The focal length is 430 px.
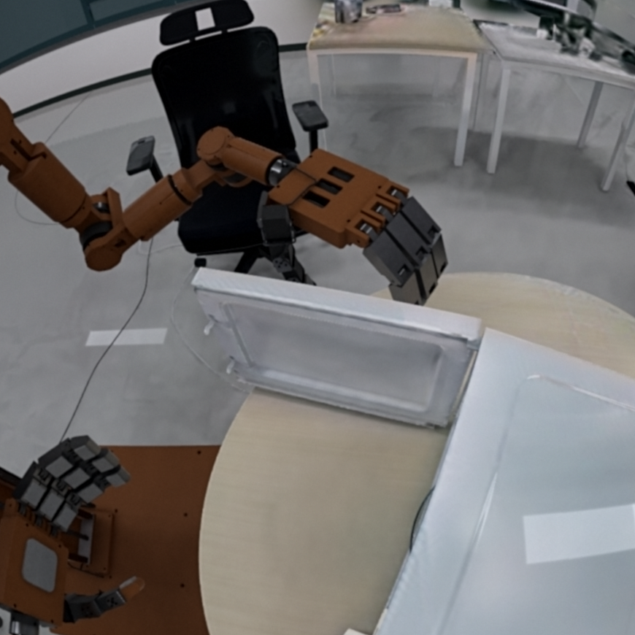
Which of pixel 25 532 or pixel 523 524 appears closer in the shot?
pixel 523 524

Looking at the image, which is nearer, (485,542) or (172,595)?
(485,542)

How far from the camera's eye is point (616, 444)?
34.5 centimetres

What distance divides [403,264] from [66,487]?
0.580 m

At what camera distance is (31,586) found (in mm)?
399

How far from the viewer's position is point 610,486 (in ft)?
1.052

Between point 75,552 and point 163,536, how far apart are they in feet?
0.834

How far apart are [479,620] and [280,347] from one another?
1.408 feet

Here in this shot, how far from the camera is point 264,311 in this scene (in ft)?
1.785

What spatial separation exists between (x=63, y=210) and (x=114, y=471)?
1.407 ft

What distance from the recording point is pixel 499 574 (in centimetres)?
29.4

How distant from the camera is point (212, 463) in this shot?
1.087m

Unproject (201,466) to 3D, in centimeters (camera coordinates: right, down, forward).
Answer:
(-31.8, 39.2, 108.5)

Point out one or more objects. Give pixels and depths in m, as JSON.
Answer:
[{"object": "white microwave oven", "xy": [579, 514], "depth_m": 0.312}]

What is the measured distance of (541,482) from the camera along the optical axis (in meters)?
0.337

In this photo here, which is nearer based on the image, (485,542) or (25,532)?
(485,542)

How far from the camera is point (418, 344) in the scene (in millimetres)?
494

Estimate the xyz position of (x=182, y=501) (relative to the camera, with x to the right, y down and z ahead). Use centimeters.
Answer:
(-36.5, 47.4, 103.0)
